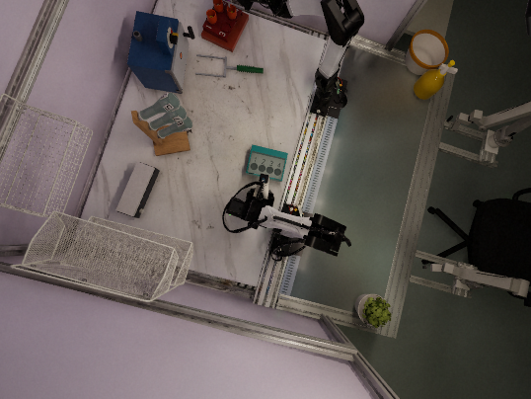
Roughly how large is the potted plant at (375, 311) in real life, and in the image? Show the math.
True span ~ 12.5 cm
Edge pixels: (356, 311), (388, 311)
Span in the image = 388 - 356 = 32 px
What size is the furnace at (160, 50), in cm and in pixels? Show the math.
True span ~ 26.9 cm
Edge pixels: (153, 88), (167, 17)
Span in the image = sqrt((167 - 153)**2 + (88 - 17)**2) = 72 px
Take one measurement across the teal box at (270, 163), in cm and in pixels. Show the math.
True span ~ 14.6 cm
Edge pixels: (248, 159), (285, 167)
Span in the image = sqrt((285 - 248)**2 + (167 - 159)**2) = 38 px
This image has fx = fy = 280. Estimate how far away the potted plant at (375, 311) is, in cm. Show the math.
Distance from the camera = focal length * true span / span in the image = 280 * 12.5 / 32 = 109.4 cm
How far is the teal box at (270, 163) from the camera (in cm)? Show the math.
Distance from the camera = focal length * true span / span in the image = 280 * 14.6 / 38 = 107.6 cm
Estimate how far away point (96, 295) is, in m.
0.680
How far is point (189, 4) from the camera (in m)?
1.169
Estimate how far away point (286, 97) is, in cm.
119.1
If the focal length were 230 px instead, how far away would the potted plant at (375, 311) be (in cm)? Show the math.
Distance from the camera = focal length * true span / span in the image = 230 * 12.5 / 32 = 89.8 cm
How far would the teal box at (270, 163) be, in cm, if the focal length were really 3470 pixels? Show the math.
Distance from the camera = focal length * true span / span in the image = 3470 * 14.6 / 38 = 1333.2 cm
